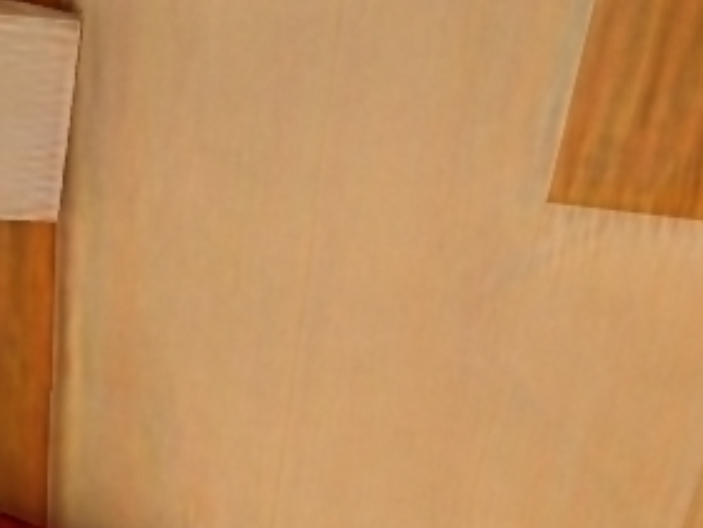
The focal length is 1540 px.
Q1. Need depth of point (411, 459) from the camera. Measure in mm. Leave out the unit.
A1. 221

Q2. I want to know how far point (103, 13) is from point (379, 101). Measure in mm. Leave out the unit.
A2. 34

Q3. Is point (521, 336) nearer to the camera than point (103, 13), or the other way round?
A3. point (103, 13)

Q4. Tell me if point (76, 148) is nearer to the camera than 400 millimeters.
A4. Yes.

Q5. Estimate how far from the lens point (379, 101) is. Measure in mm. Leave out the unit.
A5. 186

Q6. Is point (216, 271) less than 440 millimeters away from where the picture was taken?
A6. Yes.

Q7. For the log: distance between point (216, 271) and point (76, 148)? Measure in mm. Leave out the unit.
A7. 25

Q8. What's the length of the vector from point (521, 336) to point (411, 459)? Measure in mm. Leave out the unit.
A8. 27

